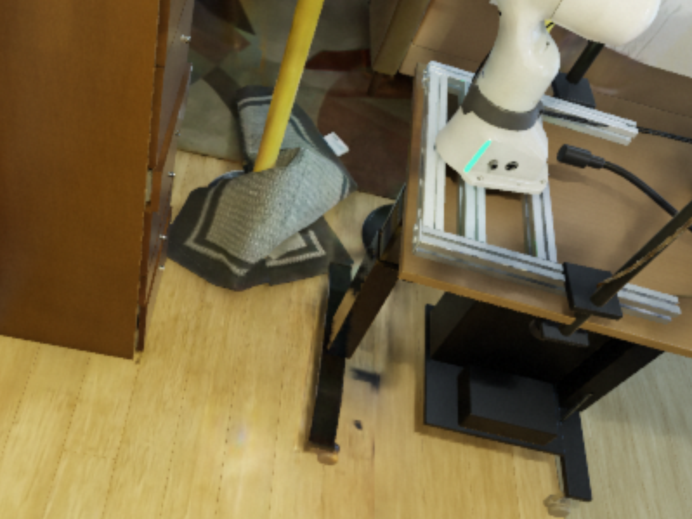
What's the camera depth reading for the yellow tube located at 295,63?
[A] 1.8 meters [B] 0.9 meters
Answer: A
Distance, the drawer located at 162,80 to the yellow tube located at 295,63?
[A] 0.4 meters [B] 0.7 meters
Answer: B
For the log: distance between the spot at 538,434 and the spot at 396,82?
[A] 1.7 meters [B] 0.8 meters
Answer: A
